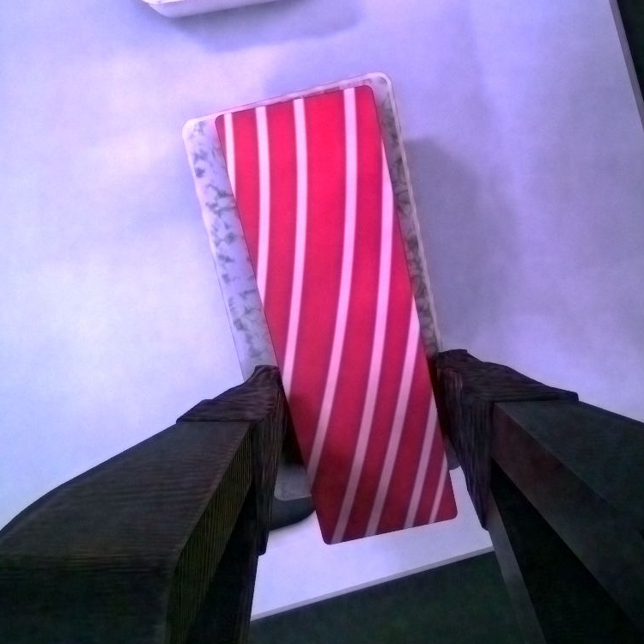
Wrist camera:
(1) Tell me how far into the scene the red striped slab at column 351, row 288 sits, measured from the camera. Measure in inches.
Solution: ~5.3 in
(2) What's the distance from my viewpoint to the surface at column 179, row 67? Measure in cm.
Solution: ~18.8 cm
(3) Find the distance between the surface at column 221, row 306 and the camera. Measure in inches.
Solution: ~7.9 in
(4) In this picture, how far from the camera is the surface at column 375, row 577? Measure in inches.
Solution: ~8.5 in
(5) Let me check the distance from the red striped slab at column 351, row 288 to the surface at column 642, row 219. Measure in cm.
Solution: ~9.3 cm
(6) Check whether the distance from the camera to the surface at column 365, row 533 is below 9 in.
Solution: Yes
